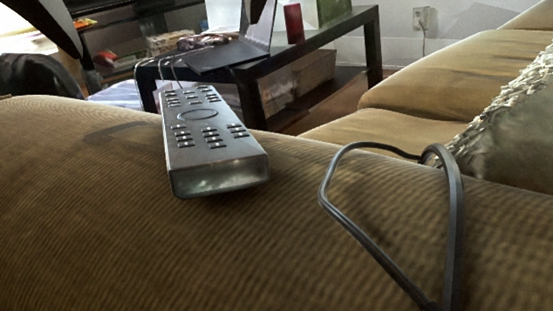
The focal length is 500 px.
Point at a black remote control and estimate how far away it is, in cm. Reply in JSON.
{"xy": [194, 129], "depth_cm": 26.5}
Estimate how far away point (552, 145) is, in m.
0.211
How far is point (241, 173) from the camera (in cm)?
21.9
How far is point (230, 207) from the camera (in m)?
0.226
